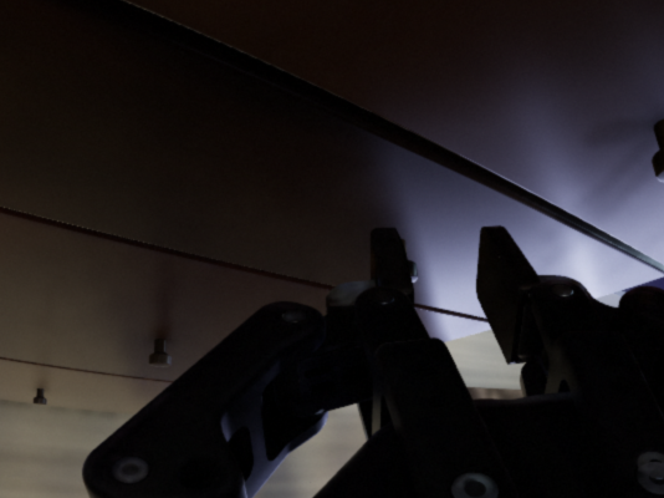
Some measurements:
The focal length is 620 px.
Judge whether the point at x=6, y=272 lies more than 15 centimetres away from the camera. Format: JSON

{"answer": true}

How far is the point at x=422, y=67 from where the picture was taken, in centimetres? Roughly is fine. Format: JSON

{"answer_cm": 14}

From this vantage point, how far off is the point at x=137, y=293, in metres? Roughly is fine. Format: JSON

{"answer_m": 0.30}

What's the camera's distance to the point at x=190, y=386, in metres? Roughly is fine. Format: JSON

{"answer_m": 0.10}

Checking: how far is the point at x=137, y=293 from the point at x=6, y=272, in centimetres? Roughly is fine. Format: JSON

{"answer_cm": 7}

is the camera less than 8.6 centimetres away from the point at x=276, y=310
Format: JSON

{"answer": false}

